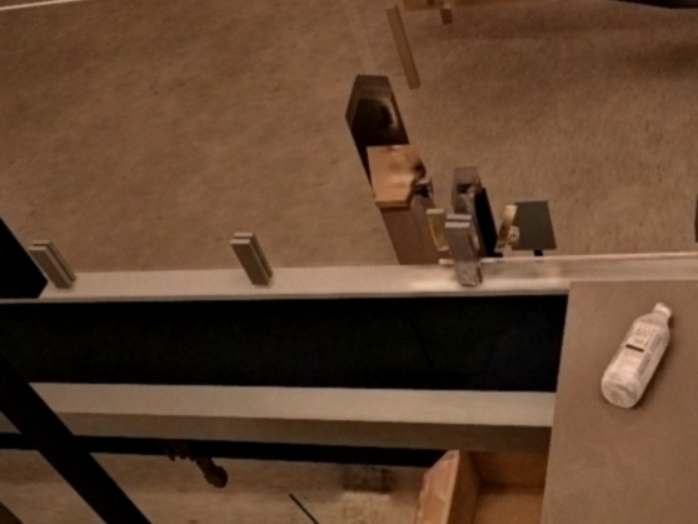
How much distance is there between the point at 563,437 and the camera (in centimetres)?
152.0

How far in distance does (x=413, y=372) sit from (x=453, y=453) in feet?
0.791

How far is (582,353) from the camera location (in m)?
1.624

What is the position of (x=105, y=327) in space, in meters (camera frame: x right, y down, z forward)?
(-0.578, 0.155, 2.312)

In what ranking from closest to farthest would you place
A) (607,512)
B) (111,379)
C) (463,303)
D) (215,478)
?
(607,512), (463,303), (111,379), (215,478)

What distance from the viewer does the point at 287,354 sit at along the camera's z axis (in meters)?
2.212

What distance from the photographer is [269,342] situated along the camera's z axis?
219.2 centimetres

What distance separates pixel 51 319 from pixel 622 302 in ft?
4.550

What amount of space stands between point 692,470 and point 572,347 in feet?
1.043

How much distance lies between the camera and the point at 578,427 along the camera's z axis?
4.999 feet

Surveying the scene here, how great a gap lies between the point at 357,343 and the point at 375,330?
0.238 feet

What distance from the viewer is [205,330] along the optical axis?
87.44 inches

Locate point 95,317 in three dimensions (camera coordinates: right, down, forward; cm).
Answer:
(-59.6, 13.0, 229.0)

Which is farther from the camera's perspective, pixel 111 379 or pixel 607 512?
pixel 111 379

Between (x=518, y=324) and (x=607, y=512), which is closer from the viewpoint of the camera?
(x=607, y=512)

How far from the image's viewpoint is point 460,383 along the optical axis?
212.8cm

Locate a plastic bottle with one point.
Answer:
(634, 377)

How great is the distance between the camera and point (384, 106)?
2.475m
